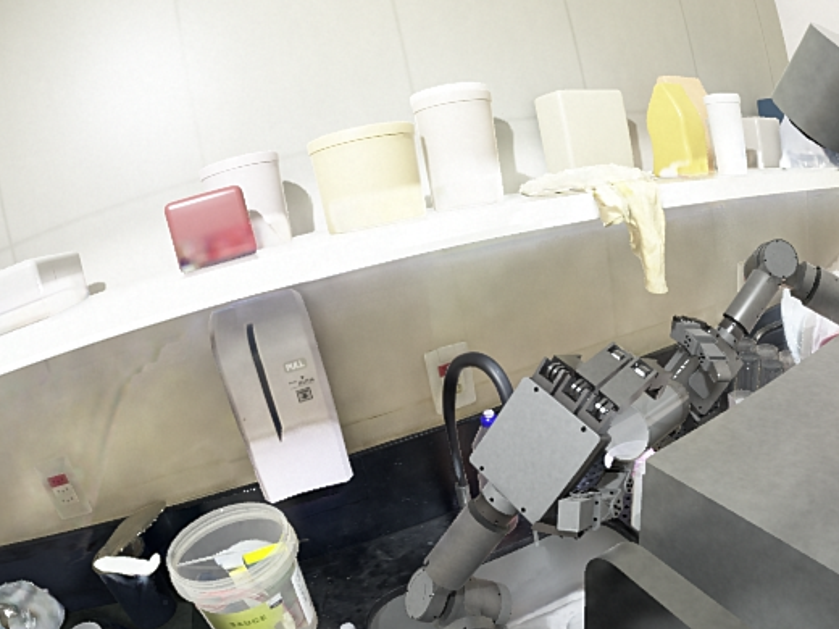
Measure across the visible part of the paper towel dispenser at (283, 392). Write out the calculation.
True span ≈ 14.2 cm
Edge pixels: (230, 408), (327, 380)
Apparent span = √((327 − 230)² + (408 − 380)²) = 101 px
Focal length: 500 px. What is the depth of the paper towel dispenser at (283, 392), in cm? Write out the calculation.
Distance from the camera = focal length × true span / apparent span = 500 × 14.2 / 101 = 70.3 cm
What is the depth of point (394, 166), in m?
0.506
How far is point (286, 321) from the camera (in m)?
0.668
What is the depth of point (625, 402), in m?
0.403
